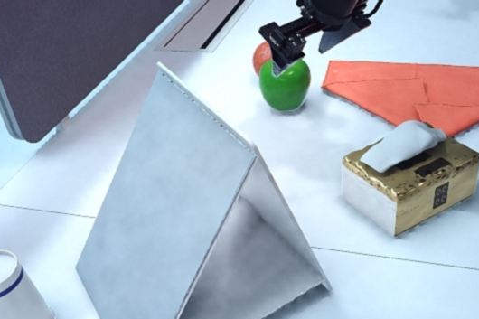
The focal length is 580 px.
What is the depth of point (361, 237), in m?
0.670
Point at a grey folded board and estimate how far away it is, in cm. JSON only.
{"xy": [150, 276], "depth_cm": 54.1}
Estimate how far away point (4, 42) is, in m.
0.775
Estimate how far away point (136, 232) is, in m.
0.574
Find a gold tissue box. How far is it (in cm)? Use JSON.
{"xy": [409, 172], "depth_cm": 66.0}
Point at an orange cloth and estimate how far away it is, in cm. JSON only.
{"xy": [387, 82], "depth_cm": 93.2}
